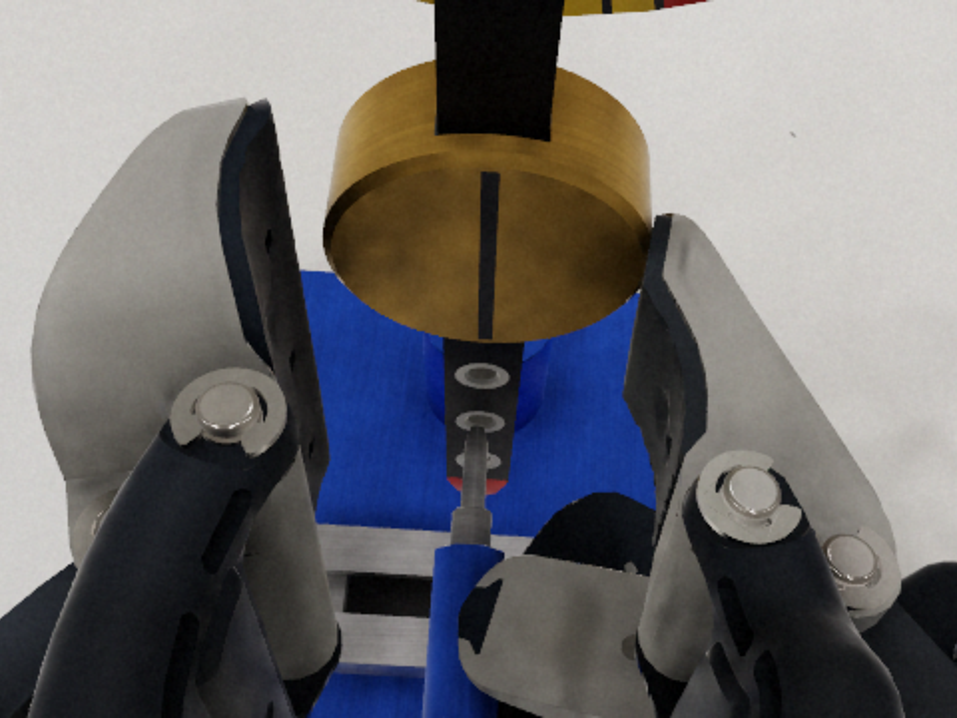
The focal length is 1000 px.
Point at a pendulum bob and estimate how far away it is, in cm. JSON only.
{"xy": [587, 242], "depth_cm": 11.7}
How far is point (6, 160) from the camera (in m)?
0.351
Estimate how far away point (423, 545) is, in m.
0.264
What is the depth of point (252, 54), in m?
0.384
